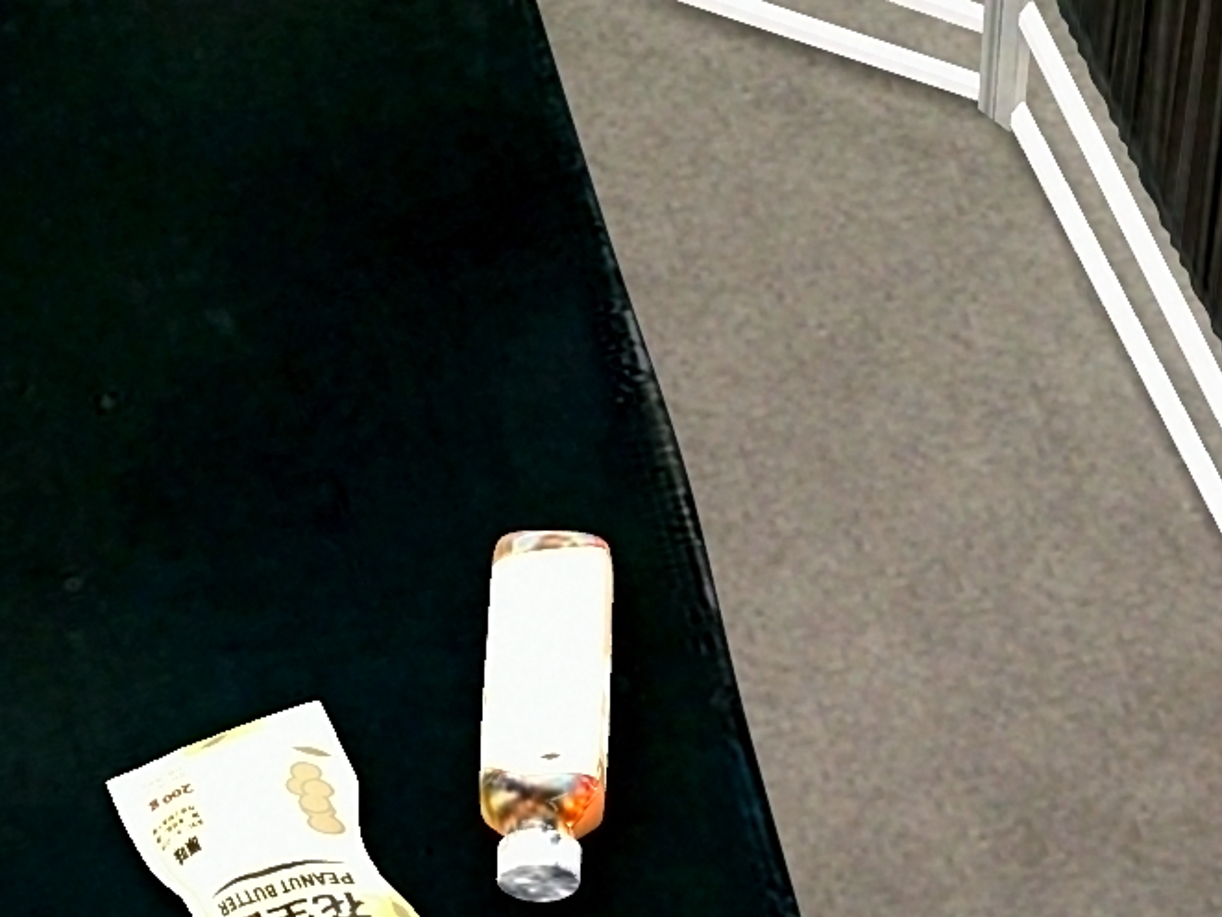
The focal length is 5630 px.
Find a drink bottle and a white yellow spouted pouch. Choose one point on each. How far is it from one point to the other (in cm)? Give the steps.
Drink bottle: at (549, 782), depth ≈ 268.1 cm
White yellow spouted pouch: at (265, 871), depth ≈ 269.9 cm
Gap across the image ≈ 14.3 cm
Depth gap = 269.9 - 268.1 = 1.8 cm
Straight-line distance = √(gap across the image² + depth gap²) = √(14.3² + 1.8²) = 14.4 cm
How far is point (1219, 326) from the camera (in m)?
3.539
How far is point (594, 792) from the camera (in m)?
2.690
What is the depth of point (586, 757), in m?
2.689
